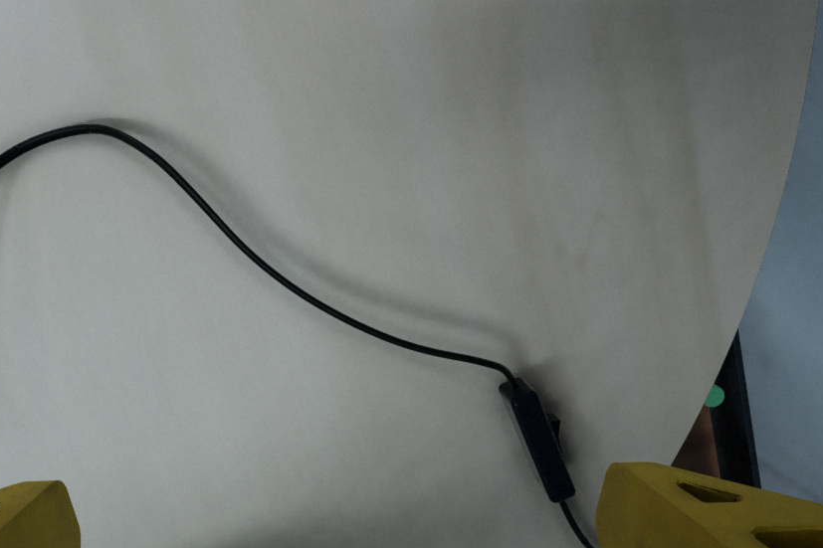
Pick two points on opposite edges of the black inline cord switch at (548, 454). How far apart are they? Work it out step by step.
True span ≈ 6.3 cm
Opposite edges: (517, 377), (567, 499)
Apparent span = sqrt((567 - 517)^2 + (499 - 377)^2) = 132 px
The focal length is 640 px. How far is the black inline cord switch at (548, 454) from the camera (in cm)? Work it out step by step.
Distance from the camera = focal length * true span / apparent span = 640 * 6.3 / 132 = 30.5 cm
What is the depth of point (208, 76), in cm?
29.1
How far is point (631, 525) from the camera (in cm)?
8.6
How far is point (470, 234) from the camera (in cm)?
30.8
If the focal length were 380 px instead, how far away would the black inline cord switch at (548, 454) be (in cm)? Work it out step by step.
Distance from the camera = focal length * true span / apparent span = 380 * 6.3 / 132 = 18.1 cm
